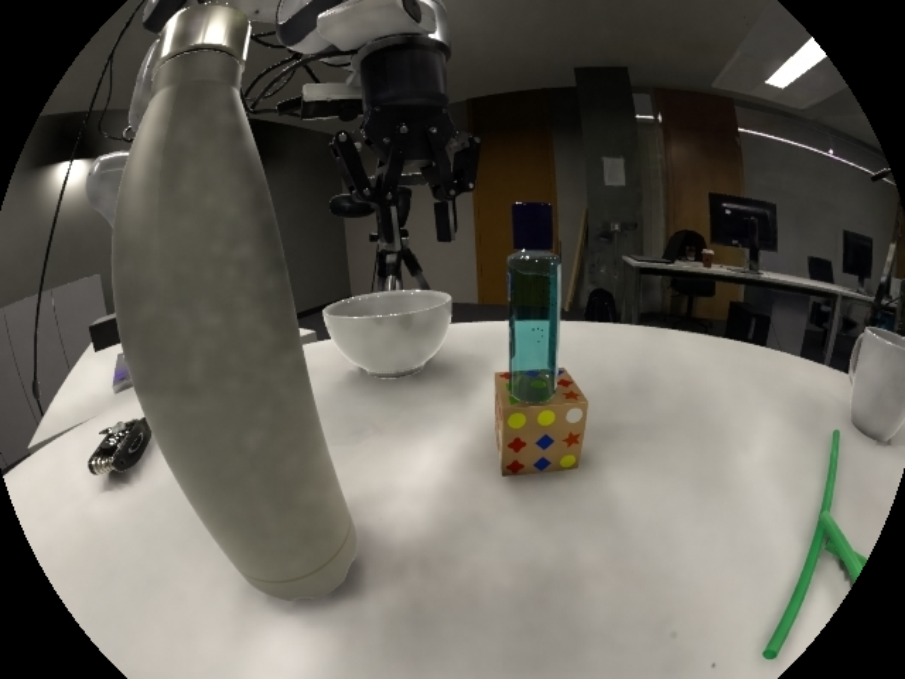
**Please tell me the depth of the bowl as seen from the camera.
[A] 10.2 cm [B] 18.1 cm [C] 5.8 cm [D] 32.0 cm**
[D]

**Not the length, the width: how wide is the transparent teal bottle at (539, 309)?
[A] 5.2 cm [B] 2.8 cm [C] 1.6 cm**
[B]

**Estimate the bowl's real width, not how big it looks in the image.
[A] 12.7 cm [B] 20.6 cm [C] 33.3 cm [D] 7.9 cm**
[A]

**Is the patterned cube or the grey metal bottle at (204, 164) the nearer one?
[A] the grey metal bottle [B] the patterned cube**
[A]

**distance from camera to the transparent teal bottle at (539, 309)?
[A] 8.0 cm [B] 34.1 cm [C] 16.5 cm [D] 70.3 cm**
[C]

